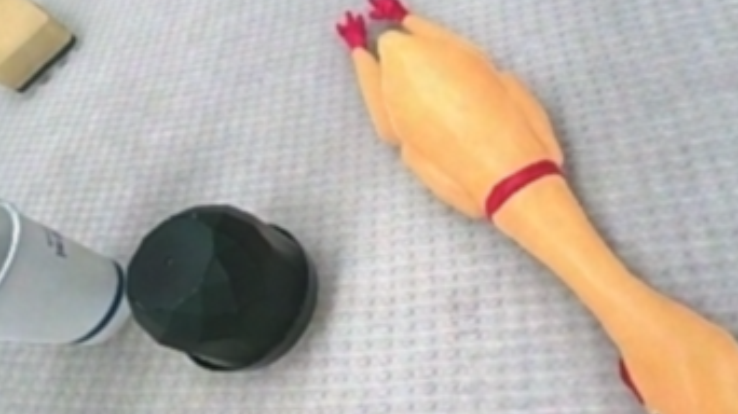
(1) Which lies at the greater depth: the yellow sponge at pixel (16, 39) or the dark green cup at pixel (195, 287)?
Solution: The yellow sponge
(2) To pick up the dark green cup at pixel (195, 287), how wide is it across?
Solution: 3.2 in
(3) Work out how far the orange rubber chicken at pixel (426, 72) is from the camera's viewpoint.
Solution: 10.2 in
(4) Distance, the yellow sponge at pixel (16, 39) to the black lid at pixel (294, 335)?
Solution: 15.6 in
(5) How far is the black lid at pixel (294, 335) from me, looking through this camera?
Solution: 10.5 in
